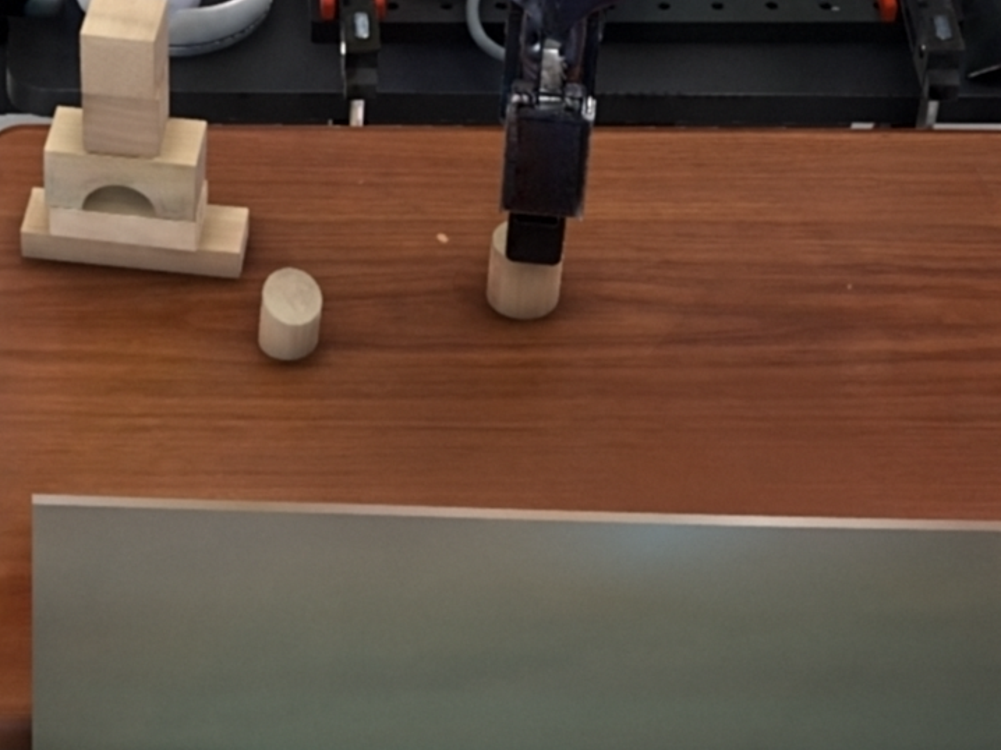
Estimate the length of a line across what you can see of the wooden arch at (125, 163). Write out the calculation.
Actual size ≈ 6.5 cm
Edges: (44, 155), (204, 171)
Size in pixels = √((204 − 44)² + (171 − 155)²) = 161 px
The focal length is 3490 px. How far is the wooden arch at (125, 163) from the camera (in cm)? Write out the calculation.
Distance = focal length × actual size ÷ size in pixels = 3490 × 6.5 ÷ 161 = 140.9 cm
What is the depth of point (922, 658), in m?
1.158
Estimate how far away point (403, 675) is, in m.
1.166
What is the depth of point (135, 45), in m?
1.345
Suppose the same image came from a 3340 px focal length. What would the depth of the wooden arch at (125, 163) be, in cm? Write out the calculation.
Distance = focal length × actual size ÷ size in pixels = 3340 × 6.5 ÷ 161 = 134.8 cm
